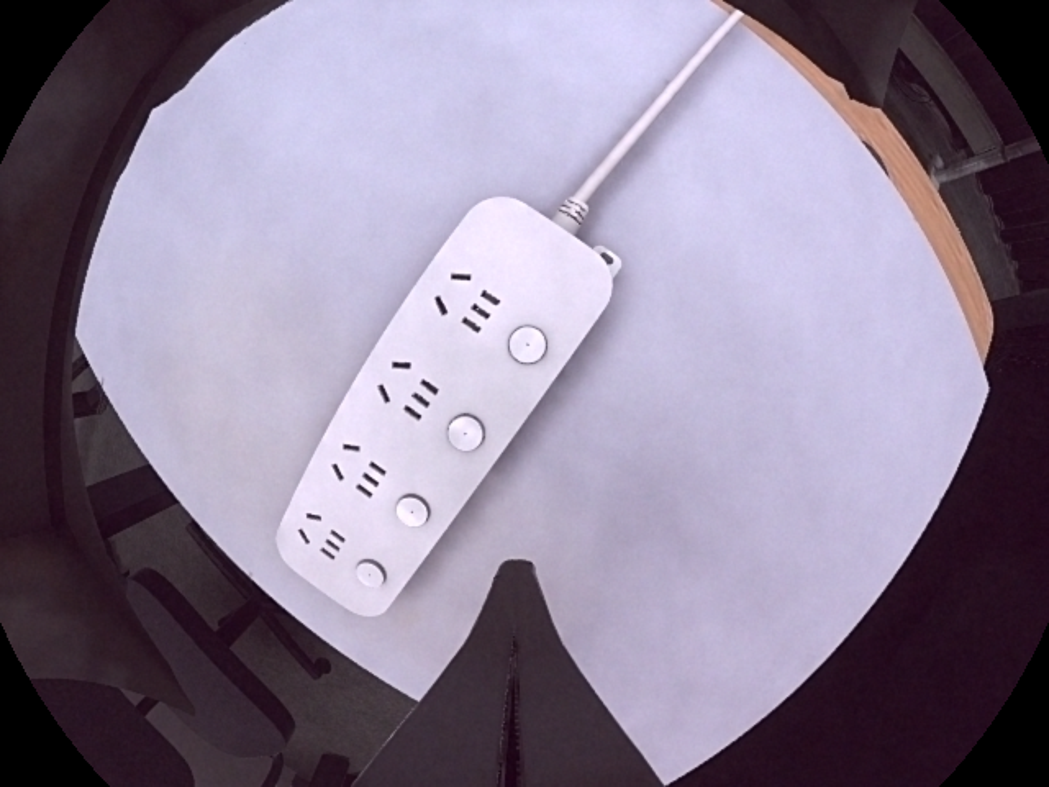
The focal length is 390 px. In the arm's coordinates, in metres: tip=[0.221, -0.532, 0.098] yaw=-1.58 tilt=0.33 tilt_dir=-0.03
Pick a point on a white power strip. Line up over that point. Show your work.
White power strip: at (399, 428)
Going straight down, the gripper lands at: (518, 469)
Offset right in the image ~ -0.048 m
Offset up in the image ~ 0.027 m
Image right, in the arm's axes = (cos(yaw), sin(yaw)) = (cos(-1.58), sin(-1.58)) = (-0.009, -1.000)
Image up, in the arm's axes = (-sin(yaw), cos(yaw)) = (1.000, -0.009)
Move = offset right * image right + offset up * image up = -0.048 * (-0.009, -1.000) + 0.027 * (1.000, -0.009) = (0.027, 0.048) m
Goal = tip + move = (0.221, -0.532) + (0.027, 0.048) = (0.248, -0.484) m
Distance to move = sqrt(0.027**2 + 0.048**2) = 0.055 m
Lined up before moving (within 0.02 m)? 0.055 >= 0.02, so no
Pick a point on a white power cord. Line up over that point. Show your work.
White power cord: at (653, 112)
Going straight down, the gripper lands at: (518, 469)
Offset right in the image ~ 0.064 m
Offset up in the image ~ 0.173 m
Image right, in the arm's axes = (cos(yaw), sin(yaw)) = (cos(-1.58), sin(-1.58)) = (-0.009, -1.000)
Image up, in the arm's axes = (-sin(yaw), cos(yaw)) = (1.000, -0.009)
Move = offset right * image right + offset up * image up = 0.064 * (-0.009, -1.000) + 0.173 * (1.000, -0.009) = (0.172, -0.066) m
Goal = tip + move = (0.221, -0.532) + (0.172, -0.066) = (0.393, -0.598) m
Distance to move = sqrt(0.172**2 + (-0.066)**2) = 0.184 m
Lined up before moving (within 0.02 m)? 0.184 >= 0.02, so no
